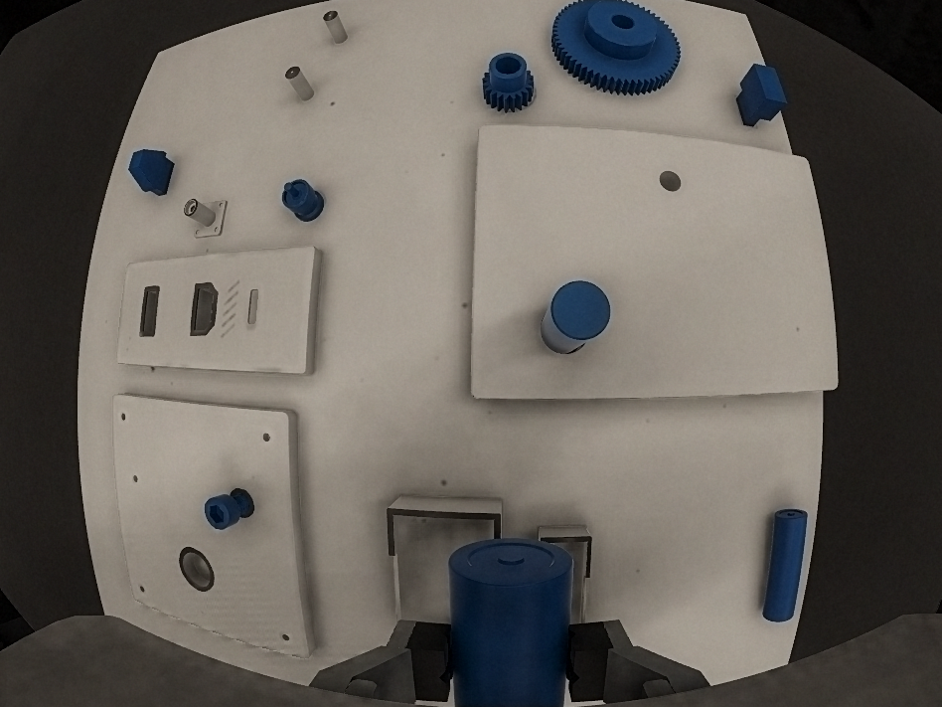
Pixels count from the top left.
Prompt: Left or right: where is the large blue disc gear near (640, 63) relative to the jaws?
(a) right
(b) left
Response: (a) right

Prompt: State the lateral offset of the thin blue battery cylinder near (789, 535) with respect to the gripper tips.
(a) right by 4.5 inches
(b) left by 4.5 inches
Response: (a) right by 4.5 inches

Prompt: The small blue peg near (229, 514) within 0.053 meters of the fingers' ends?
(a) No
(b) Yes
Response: (a) No

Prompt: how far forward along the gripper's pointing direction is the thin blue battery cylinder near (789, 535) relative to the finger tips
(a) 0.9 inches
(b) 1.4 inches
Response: (b) 1.4 inches

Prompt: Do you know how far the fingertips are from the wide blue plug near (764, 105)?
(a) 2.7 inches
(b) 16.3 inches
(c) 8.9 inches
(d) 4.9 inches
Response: (c) 8.9 inches

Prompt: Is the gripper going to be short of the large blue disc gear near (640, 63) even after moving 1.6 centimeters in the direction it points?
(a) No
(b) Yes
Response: (b) Yes

